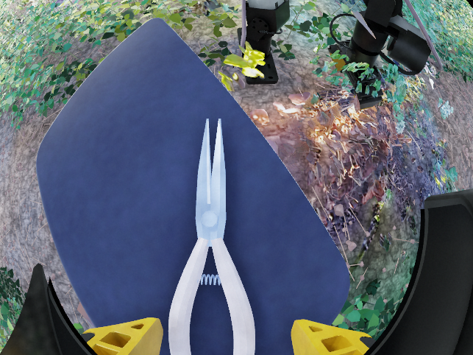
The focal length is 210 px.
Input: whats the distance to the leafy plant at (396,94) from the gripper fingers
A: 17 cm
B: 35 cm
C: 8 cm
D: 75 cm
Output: B: 35 cm
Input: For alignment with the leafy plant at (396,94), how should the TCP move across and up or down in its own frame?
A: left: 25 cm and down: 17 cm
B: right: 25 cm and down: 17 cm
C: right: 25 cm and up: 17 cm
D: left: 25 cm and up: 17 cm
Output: C: right: 25 cm and up: 17 cm
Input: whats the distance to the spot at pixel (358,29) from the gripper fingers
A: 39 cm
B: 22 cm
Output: A: 39 cm
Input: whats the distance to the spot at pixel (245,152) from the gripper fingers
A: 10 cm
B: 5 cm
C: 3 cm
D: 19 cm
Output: A: 10 cm
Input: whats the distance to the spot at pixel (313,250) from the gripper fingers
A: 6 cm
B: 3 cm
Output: A: 6 cm
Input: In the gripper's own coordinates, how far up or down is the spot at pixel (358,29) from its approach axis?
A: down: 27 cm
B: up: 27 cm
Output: B: up: 27 cm
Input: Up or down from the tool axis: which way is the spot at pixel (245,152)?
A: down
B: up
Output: B: up
